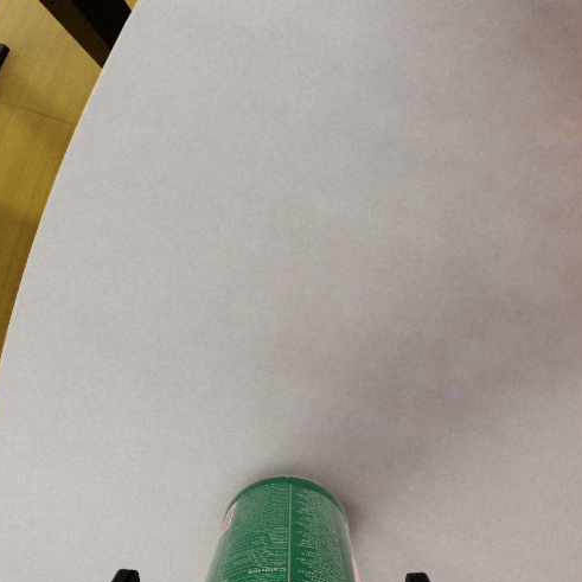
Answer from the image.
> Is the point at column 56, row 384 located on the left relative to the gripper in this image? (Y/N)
Y
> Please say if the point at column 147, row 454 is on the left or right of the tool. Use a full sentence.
To grasp the point at column 147, row 454, the jaws have to slide left.
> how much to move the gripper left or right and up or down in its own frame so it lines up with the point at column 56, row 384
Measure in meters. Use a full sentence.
In the gripper's own frame, pointing the fingers straight at the point at column 56, row 384 calls for a shift of 0.101 meters left and 0.053 meters up.
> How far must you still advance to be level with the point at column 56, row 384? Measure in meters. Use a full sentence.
In the pointing direction, the distance still to close between the jaws and the point at column 56, row 384 is 0.054 meters.
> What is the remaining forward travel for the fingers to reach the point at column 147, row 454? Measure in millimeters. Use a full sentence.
Moving straight along its axis, the tool tip reaches the level of the point at column 147, row 454 after 54 millimeters.
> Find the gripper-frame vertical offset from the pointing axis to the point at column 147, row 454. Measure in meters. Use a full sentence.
For the arm to point straight at the point at column 147, row 454, its up/down shift in the gripper's own frame is 0.024 meters up.
